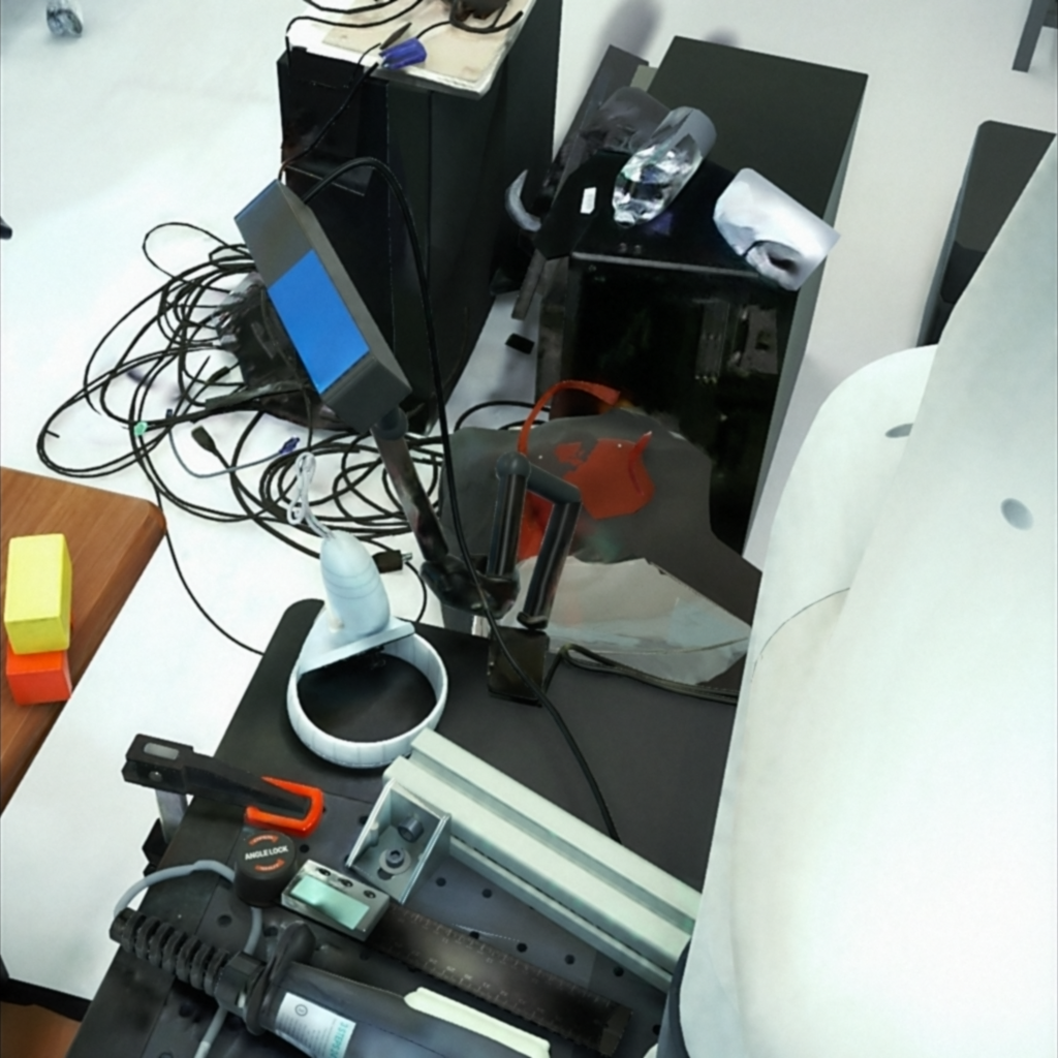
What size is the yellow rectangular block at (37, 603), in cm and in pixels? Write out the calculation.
Real size ≈ 6.6 cm
Opposite edges: (36, 652), (40, 535)
Apparent size = √((40 − 36)² + (652 − 535)²) = 117 px
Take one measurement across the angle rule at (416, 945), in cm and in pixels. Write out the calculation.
Real size ≈ 21.4 cm
Opposite edges: (235, 854), (616, 1045)
Apparent size = √((616 − 235)² + (1045 − 854)²) = 426 px
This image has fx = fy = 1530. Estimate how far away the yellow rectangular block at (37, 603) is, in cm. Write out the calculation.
Depth = focal length × real size / apparent size = 1530 × 6.6 / 117 = 86.3 cm
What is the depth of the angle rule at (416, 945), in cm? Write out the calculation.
Depth = focal length × real size / apparent size = 1530 × 21.4 / 426 = 76.9 cm
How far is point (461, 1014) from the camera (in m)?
0.729
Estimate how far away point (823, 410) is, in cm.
49.3
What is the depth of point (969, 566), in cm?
32.9
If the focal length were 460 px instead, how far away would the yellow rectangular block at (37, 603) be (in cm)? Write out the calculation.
Depth = focal length × real size / apparent size = 460 × 6.6 / 117 = 25.9 cm
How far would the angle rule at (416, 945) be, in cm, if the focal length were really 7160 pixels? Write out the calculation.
Depth = focal length × real size / apparent size = 7160 × 21.4 / 426 = 359.7 cm
